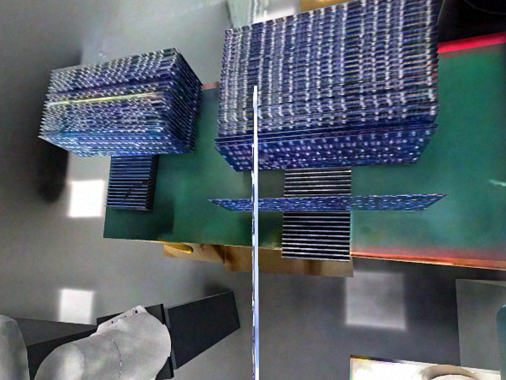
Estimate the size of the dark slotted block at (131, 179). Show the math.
True size ~ 14.9 cm
Endpoints: (128, 209), (135, 155)
Apparent size = sqrt((135 - 128)**2 + (209 - 155)**2) = 54 px
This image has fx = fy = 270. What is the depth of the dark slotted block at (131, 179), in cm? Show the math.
Depth = focal length * true size / apparent size = 270 * 14.9 / 54 = 74.5 cm
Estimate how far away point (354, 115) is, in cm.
44.8
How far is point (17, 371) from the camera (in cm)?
37.4
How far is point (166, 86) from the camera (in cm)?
58.1
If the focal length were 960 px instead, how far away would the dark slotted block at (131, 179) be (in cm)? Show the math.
Depth = focal length * true size / apparent size = 960 * 14.9 / 54 = 264.9 cm
